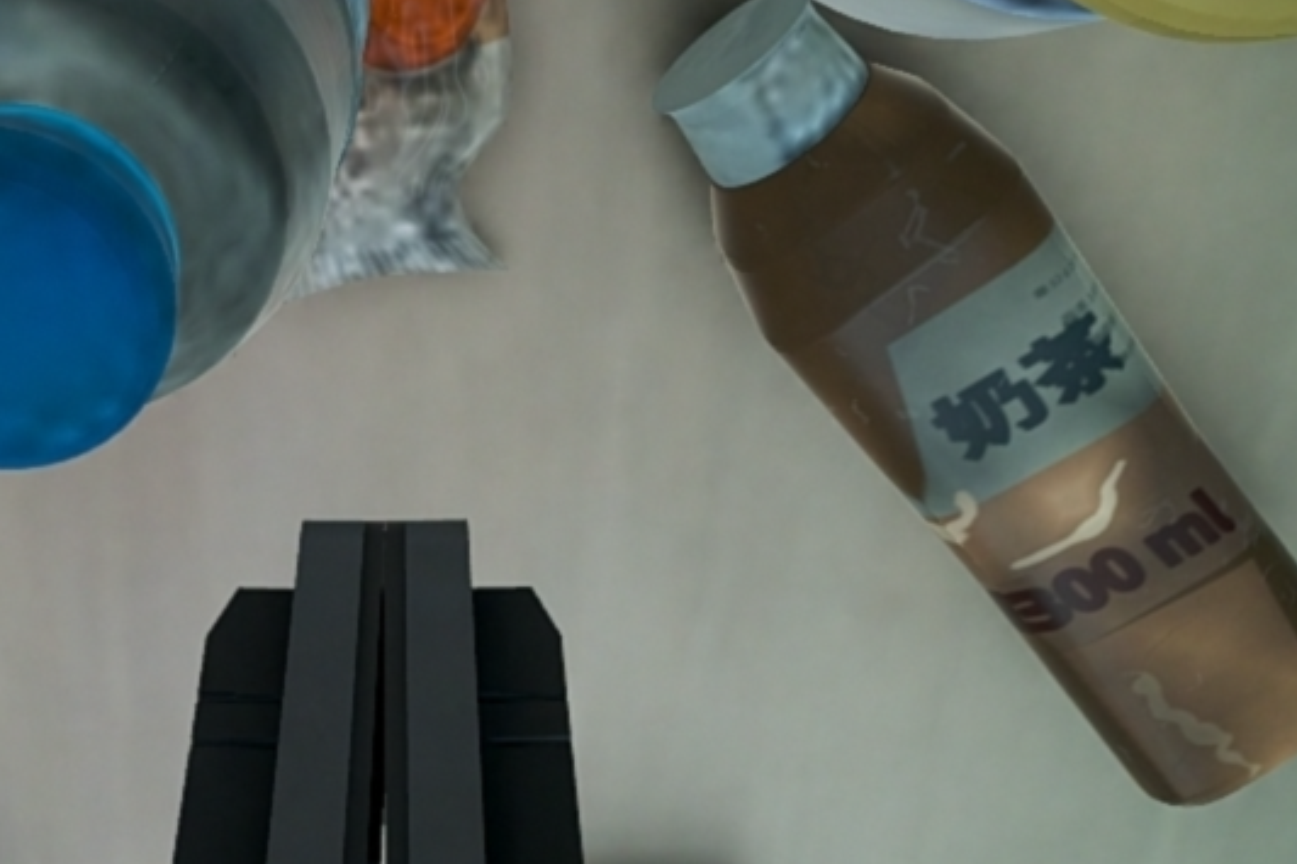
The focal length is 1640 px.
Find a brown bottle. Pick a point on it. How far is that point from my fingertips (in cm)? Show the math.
Where the fingertips would meet: pixel (387, 654), depth: about 13.5 cm
Brown bottle: pixel (1159, 638), depth: about 30.7 cm
Ahead = object depth - fingertip depth = 30.7 - 13.5 = 17.2 cm
Right of the fingertips: about 14.0 cm
Down from the fingertips: about 2.2 cm
Straight-line distance = sqrt(ahead^2 + right^2 + down^2) = sqrt(17.2^2 + 14.0^2 + 2.2^2) = 22.3 cm
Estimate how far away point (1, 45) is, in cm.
17.3
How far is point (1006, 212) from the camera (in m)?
0.270
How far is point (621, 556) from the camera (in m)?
0.357
